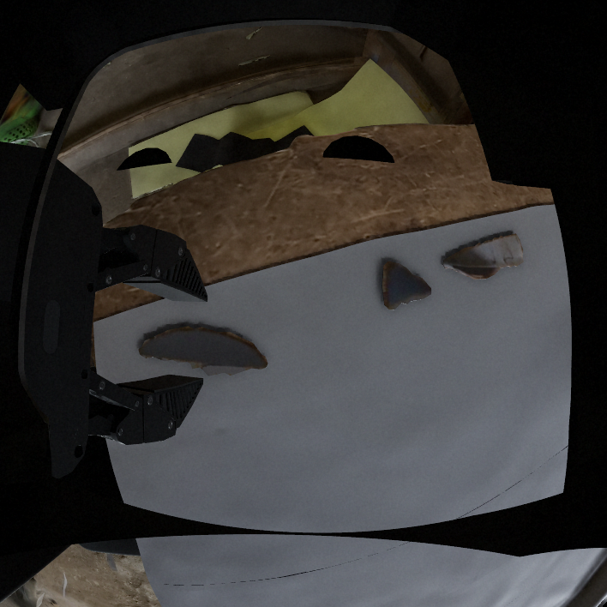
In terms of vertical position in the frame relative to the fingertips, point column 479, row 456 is further down.
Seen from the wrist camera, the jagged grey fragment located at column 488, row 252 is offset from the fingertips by 26.7 cm right.
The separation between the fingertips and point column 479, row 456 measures 29.2 cm.
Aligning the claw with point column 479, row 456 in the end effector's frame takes 25.6 cm right and 12.2 cm down.
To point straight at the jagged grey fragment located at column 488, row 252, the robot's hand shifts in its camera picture up.
